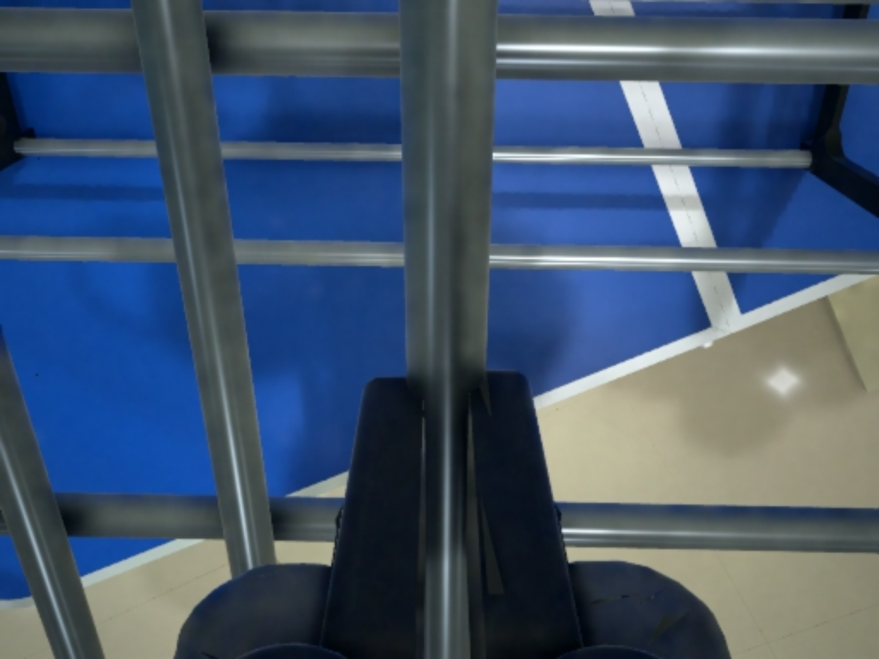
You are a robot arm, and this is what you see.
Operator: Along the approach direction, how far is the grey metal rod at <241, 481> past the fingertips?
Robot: Approximately 2.7 cm.
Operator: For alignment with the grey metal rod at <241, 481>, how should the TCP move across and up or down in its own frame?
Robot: It's 3.4 cm to the left and 2.7 cm down.
